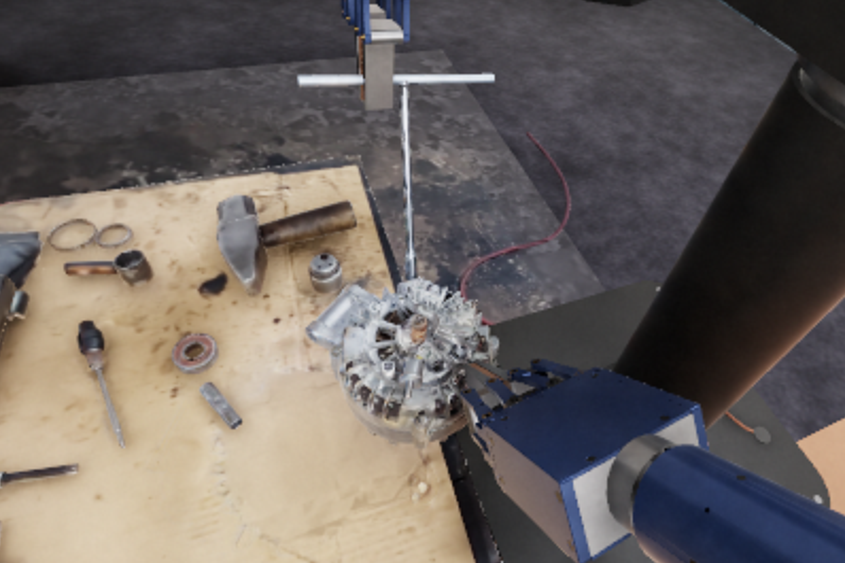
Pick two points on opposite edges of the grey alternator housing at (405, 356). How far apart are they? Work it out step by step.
Physical size: about 12.8 cm
Endpoints: (344, 393), (481, 312)
Size in pixels = sqrt((481 - 344)^2 + (393 - 312)^2) = 159 px
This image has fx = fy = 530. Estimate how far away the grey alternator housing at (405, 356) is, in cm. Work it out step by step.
Distance = focal length * physical size / size in pixels = 530 * 12.8 / 159 = 42.7 cm
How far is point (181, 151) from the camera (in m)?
1.69
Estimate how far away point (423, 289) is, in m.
0.43
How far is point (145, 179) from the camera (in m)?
1.59
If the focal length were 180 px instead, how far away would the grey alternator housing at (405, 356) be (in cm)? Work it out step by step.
Distance = focal length * physical size / size in pixels = 180 * 12.8 / 159 = 14.5 cm
